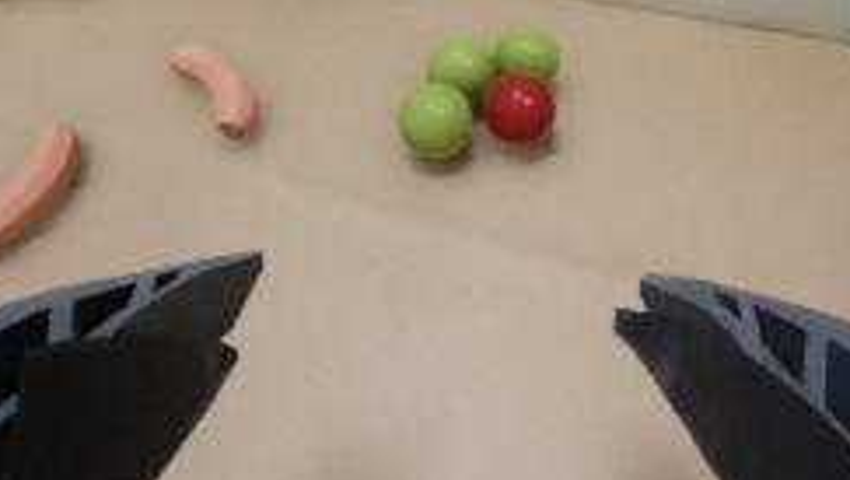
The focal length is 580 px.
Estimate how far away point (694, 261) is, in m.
0.248
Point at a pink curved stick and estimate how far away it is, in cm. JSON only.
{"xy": [239, 120], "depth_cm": 26.4}
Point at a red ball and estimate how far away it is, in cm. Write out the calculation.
Position in the image: (533, 103)
Endpoints: (519, 73), (519, 147)
Apparent size = 147 - 73 = 74 px
Actual size: about 3.3 cm
Depth = focal length * actual size / apparent size = 580 * 3.3 / 74 = 25.9 cm
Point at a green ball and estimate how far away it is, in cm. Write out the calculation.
Position in the image: (425, 106)
Endpoints: (399, 120), (471, 120)
Apparent size = 471 - 399 = 72 px
Actual size: about 3.1 cm
Depth = focal length * actual size / apparent size = 580 * 3.1 / 72 = 25.0 cm
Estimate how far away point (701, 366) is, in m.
0.088
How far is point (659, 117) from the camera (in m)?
0.296
